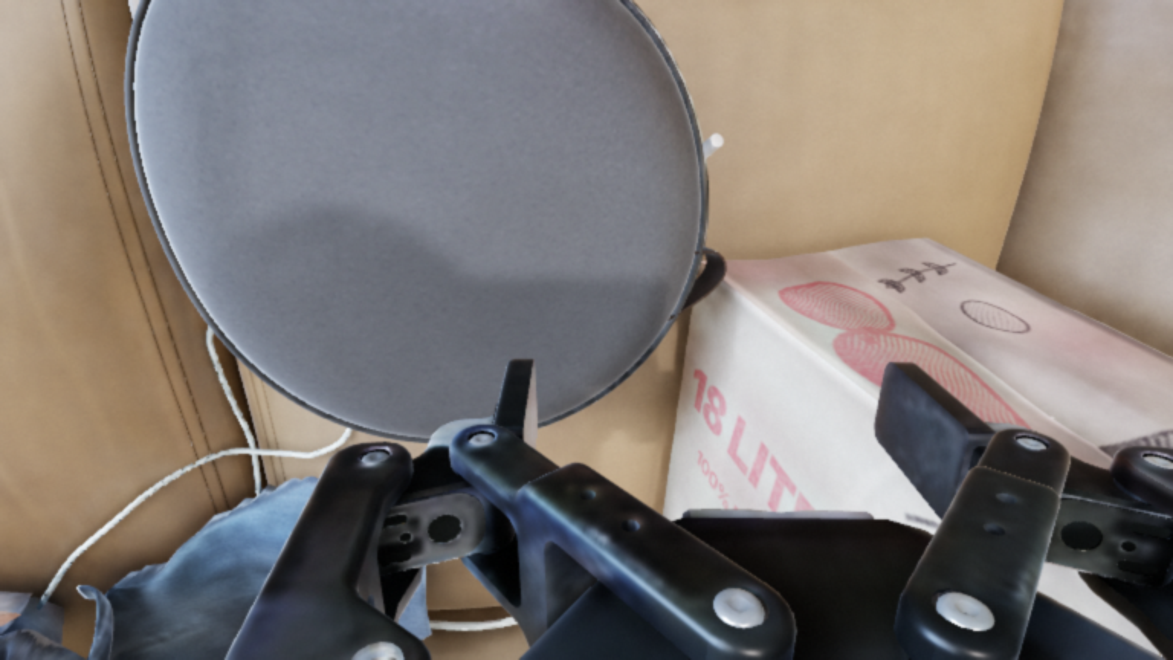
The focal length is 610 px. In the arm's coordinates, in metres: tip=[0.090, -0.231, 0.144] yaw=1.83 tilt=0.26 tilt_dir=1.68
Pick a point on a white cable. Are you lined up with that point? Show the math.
White cable: pixel (187, 468)
Going straight down, the gripper lands at: (589, 254)
Gap right in the picture ≈ -0.237 m
Gap up in the picture ≈ -0.163 m
Picture right, in the arm's axes = (cos(yaw), sin(yaw)) = (cos(1.83), sin(1.83)) = (-0.256, 0.967)
Picture up, in the arm's axes = (-sin(yaw), cos(yaw)) = (-0.967, -0.256)
Move = gap right · picture right + gap up · picture up = -0.237 · (-0.256, 0.967) + (-0.163) · (-0.967, -0.256) = (0.218, -0.187) m
Target = tip + move = (0.090, -0.231) + (0.218, -0.187) = (0.308, -0.418) m
Length of the move = √(0.218² + (-0.187)²) = 0.287 m
Lined up (within 0.02 m)? 0.287 ≥ 0.02, so no
